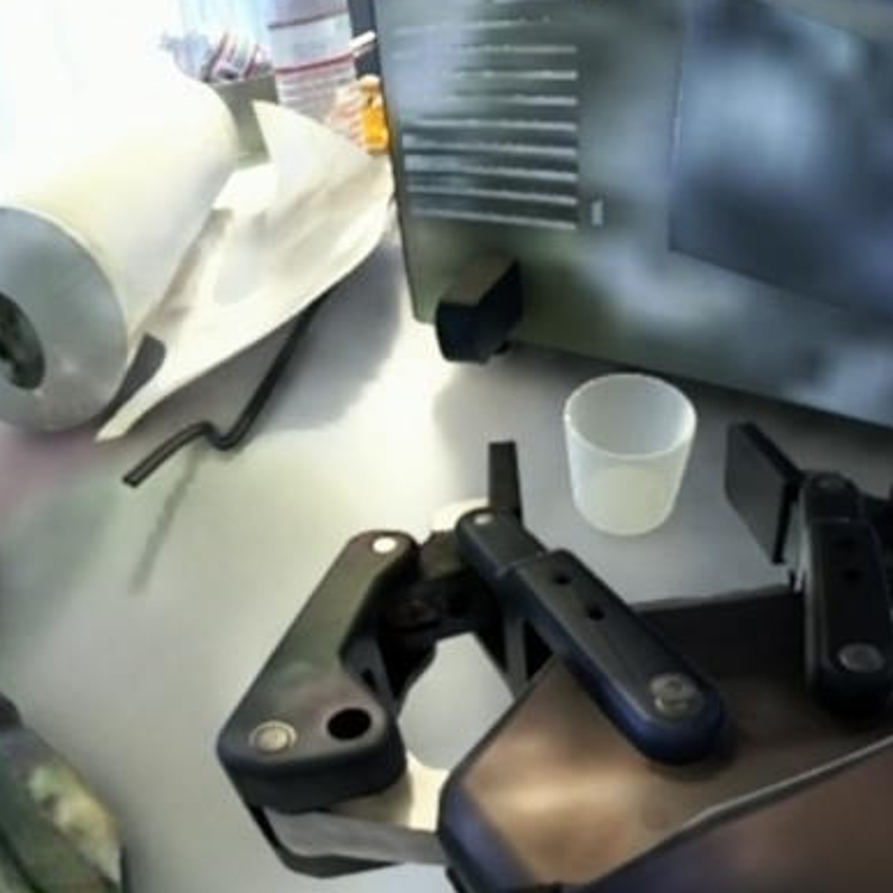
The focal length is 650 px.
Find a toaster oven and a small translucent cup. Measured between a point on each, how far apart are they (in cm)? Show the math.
Toaster oven: pixel (614, 10), depth: about 15.7 cm
Small translucent cup: pixel (616, 463), depth: about 18.0 cm
Difference in the image plane: about 12.9 cm
Depth difference = 18.0 - 15.7 = 2.3 cm
Distance = sqrt(difference in the image plane^2 + depth difference^2) = sqrt(12.9^2 + 2.3^2) = 13.1 cm
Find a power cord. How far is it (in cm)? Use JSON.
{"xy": [308, 311], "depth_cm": 31.6}
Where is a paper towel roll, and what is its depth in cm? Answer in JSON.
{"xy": [54, 292], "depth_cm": 21.6}
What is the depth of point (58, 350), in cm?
23.4
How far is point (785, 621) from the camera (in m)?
0.089
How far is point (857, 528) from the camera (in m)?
0.098
